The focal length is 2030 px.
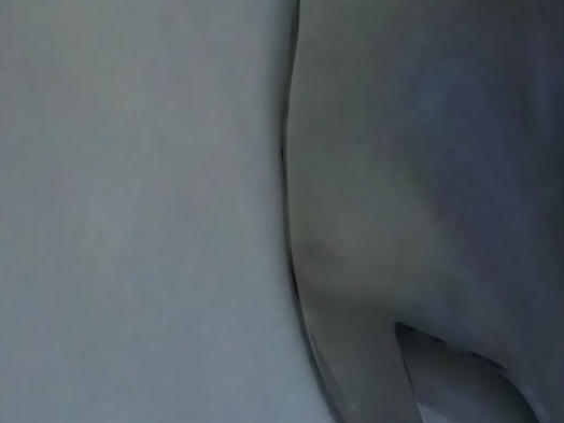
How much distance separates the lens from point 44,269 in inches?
11.14

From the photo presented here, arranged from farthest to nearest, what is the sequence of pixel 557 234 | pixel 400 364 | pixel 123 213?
pixel 557 234, pixel 400 364, pixel 123 213

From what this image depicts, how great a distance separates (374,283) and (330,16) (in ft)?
0.16

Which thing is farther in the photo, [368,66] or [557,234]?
[557,234]

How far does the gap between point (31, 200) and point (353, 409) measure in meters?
0.07

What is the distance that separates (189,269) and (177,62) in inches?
1.46

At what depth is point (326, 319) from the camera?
32.3 centimetres

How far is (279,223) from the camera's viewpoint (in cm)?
32.8

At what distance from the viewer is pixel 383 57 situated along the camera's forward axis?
0.34m

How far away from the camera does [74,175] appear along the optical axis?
29.5 centimetres

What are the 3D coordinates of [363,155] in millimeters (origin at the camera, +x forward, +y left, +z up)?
(337, -13, 9)

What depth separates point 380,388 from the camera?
0.32 metres

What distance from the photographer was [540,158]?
14.45 inches

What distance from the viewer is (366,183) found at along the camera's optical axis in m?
0.34

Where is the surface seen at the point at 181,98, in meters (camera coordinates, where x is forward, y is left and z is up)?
(0.322, 0.016, 0.018)

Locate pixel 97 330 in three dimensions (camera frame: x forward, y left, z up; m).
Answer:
(0.286, 0.026, -0.017)

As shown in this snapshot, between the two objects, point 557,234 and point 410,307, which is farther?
point 557,234

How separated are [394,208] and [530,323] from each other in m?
0.04

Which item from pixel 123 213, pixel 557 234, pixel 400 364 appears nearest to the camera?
pixel 123 213

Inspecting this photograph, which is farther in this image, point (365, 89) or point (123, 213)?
point (365, 89)

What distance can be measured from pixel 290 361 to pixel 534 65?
8.3cm

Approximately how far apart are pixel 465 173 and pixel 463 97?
0.01 metres

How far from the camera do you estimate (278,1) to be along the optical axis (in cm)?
35.3
